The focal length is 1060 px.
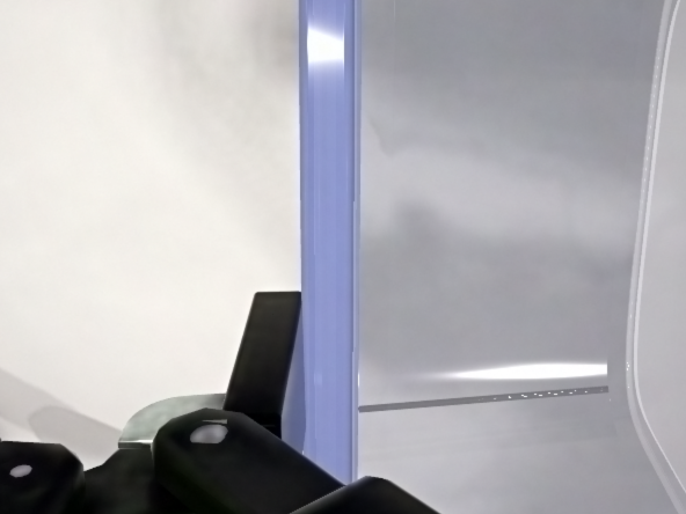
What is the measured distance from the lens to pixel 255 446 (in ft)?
0.363

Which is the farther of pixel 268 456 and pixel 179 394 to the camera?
pixel 179 394

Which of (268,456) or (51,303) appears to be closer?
(268,456)

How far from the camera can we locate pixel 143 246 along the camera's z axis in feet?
0.952

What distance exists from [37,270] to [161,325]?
3.9 cm

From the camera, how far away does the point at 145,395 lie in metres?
0.308

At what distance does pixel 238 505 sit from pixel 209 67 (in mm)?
181

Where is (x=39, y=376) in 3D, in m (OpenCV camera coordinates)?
(-0.089, 0.035, 0.316)

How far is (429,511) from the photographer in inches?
3.65

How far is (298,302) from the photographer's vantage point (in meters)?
0.151

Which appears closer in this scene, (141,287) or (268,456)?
(268,456)

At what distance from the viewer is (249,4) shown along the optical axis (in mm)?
258

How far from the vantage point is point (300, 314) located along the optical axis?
0.491 ft

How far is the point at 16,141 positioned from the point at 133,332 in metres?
0.061

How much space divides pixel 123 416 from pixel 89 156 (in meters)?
0.079

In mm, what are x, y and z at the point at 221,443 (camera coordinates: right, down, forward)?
(-13, 19, 111)

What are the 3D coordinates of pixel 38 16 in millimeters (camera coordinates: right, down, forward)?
(-78, -62, 273)

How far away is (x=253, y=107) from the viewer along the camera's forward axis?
10.52 inches

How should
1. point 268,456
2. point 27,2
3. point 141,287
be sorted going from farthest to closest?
point 141,287, point 27,2, point 268,456

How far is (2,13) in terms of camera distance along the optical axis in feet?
0.904

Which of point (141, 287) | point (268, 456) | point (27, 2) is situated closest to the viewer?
point (268, 456)

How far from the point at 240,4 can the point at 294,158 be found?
40 mm

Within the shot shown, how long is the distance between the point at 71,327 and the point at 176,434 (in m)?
0.202
